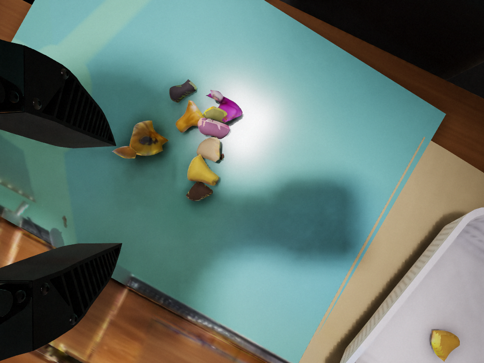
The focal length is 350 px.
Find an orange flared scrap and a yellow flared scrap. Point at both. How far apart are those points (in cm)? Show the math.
Orange flared scrap: at (189, 121), depth ≈ 22.5 cm
Yellow flared scrap: at (207, 177), depth ≈ 22.5 cm
Offset across the image ≈ 3.8 cm
Depth offset = 22.5 - 22.5 = 0.0 cm
Distance = √(offset across the image² + depth offset²) = √(3.8² + 0.0²) = 3.8 cm
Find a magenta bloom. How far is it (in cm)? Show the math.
Pixel: (227, 106)
Edge pixels: (215, 90), (234, 118)
Span in the image = √((234 - 215)² + (118 - 90)²) = 34 px
Actual span ≈ 2.2 cm
Distance from the camera = focal length · actual span / span in the image = 350 · 2.2 / 34 = 22.6 cm
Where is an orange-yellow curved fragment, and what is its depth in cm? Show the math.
Pixel: (442, 342)
Edge pixels: (433, 350), (450, 332)
Span in the image = √((450 - 433)² + (350 - 332)²) = 25 px
Actual span ≈ 1.6 cm
Distance from the camera = focal length · actual span / span in the image = 350 · 1.6 / 25 = 22.4 cm
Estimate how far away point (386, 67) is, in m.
0.23
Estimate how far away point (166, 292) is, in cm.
24.1
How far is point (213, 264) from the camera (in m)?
0.24
